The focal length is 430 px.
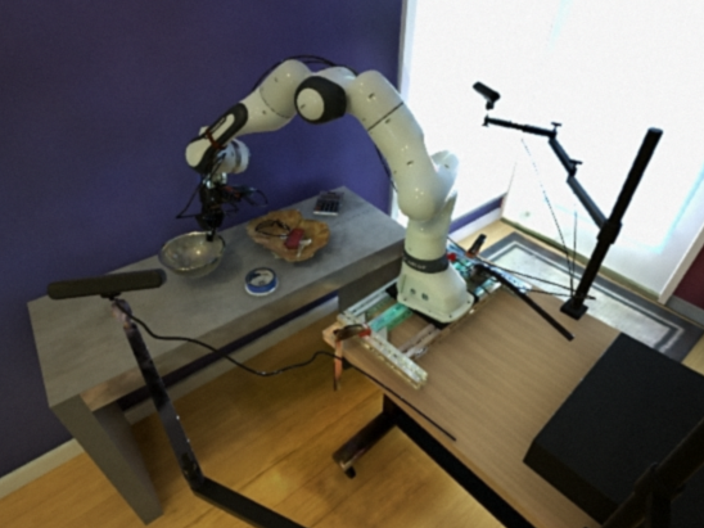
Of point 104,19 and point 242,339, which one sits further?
point 242,339

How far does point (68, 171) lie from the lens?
1196 mm

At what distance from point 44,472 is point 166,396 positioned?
4.862 feet

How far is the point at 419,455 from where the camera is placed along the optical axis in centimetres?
170.8

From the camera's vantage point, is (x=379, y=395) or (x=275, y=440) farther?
(x=379, y=395)

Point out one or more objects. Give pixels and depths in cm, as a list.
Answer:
- silver metal bowl [206,257]: 139.3 cm
- calculator [323,206]: 169.7 cm
- brown wooden tray [320,240]: 148.0 cm

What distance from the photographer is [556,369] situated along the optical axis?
3.540ft

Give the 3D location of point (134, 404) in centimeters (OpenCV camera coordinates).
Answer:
(-90.9, 58.4, 178.2)

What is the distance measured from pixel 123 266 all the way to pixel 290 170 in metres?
0.695

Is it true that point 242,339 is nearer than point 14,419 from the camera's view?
No

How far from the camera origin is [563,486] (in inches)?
32.75

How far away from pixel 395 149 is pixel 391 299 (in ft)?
1.525

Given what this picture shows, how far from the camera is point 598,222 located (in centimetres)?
109.5

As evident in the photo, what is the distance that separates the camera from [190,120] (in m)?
1.338

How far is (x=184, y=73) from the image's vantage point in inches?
49.54

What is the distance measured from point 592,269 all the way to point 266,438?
136.5 cm

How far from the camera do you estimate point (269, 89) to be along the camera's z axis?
102.8 cm

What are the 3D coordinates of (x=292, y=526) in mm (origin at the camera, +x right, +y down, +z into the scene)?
(-74, 323, 529)
